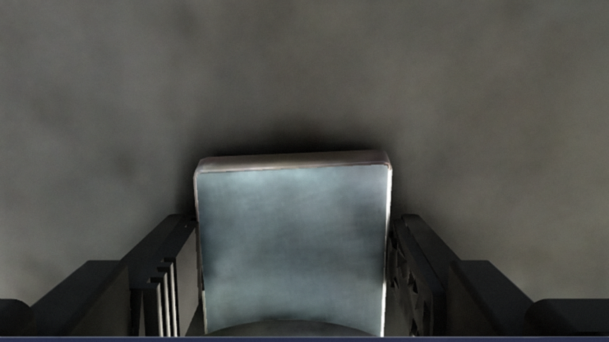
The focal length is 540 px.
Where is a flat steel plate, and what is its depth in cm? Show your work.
Pixel: (334, 201)
Opposite edges: (199, 240), (388, 243)
Span in pixels = √((388 − 199)² + (243 − 240)²) = 189 px
Actual span ≈ 3.8 cm
Depth = focal length × actual span / span in pixels = 540 × 3.8 / 189 = 10.9 cm
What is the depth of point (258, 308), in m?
0.116
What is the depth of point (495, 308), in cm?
6.1
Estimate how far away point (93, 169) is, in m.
0.111
